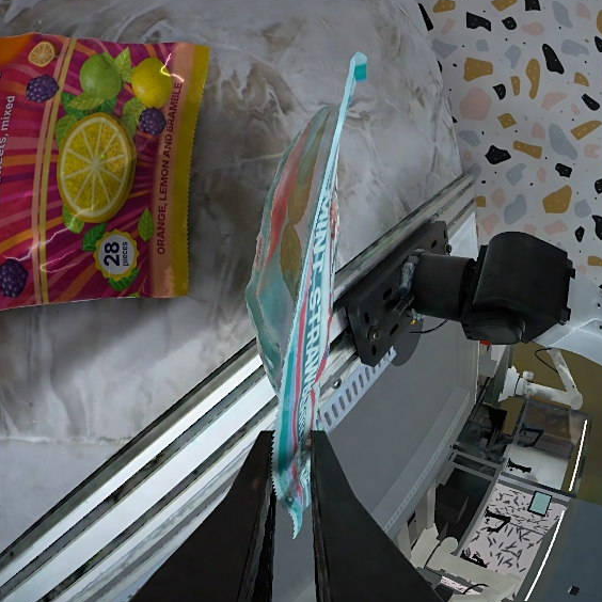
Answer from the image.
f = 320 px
What's the as-the-crow-flies distance from the teal snack bag at pixel 286,297 to pixel 127,397?
1) 6 cm
2) 13 cm
2
What's the as-the-crow-flies distance from pixel 275,321 to pixel 326,72?
1) 17 cm
2) 34 cm
3) 24 cm
4) 12 cm
3
What's the as-the-crow-flies distance from pixel 40,294 to pixel 93,349?
1) 4 cm
2) 3 cm
1
What's the as-the-crow-flies distance from pixel 56,231 to pixel 60,378?
1) 14 cm
2) 4 cm
3) 7 cm
4) 2 cm
3
So how far away from us is the teal snack bag at pixel 286,297 in this picture?
1) 14 cm
2) 4 cm
3) 7 cm
4) 2 cm
3
What's the depth to pixel 275,321?
1) 4 cm
2) 2 cm
3) 8 cm
3
Give me the depth of pixel 127,397.
1) 15 cm
2) 28 cm
1
closest to cam between pixel 326,72 and pixel 56,231?
1) pixel 326,72
2) pixel 56,231
2
